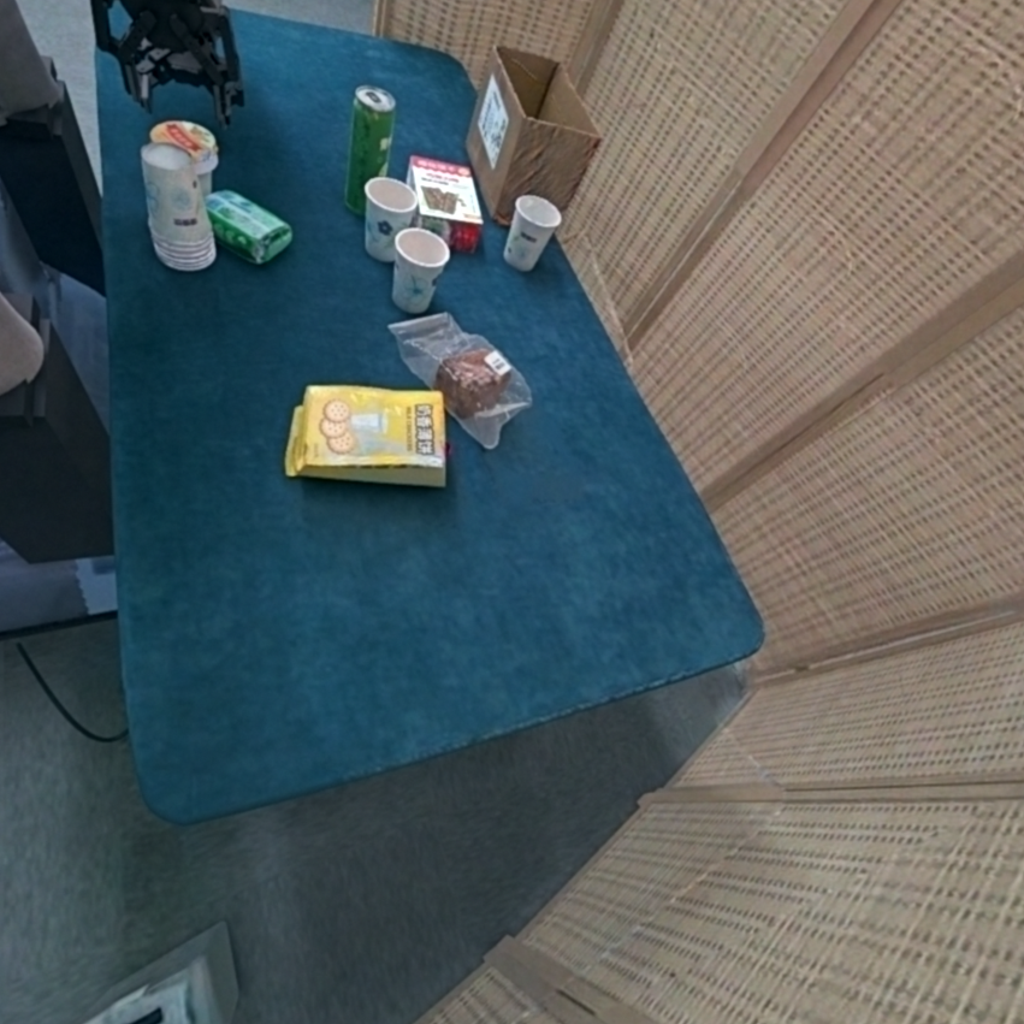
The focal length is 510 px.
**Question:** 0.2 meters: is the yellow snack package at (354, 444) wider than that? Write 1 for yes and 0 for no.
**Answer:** 0

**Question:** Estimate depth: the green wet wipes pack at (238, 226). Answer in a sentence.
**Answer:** The range from the camera to the green wet wipes pack at (238, 226) is 0.68 meters.

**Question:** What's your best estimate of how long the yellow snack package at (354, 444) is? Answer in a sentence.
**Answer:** At its longest, the yellow snack package at (354, 444) measures roughly 0.19 meters.

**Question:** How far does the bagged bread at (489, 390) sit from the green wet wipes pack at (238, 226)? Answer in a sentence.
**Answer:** As the crow flies, the green wet wipes pack at (238, 226) to the bagged bread at (489, 390) is 0.40 meters.

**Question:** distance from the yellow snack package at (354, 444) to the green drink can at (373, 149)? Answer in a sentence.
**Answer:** In the real scene, the yellow snack package at (354, 444) and the green drink can at (373, 149) are separated by 0.48 meters, point to point.

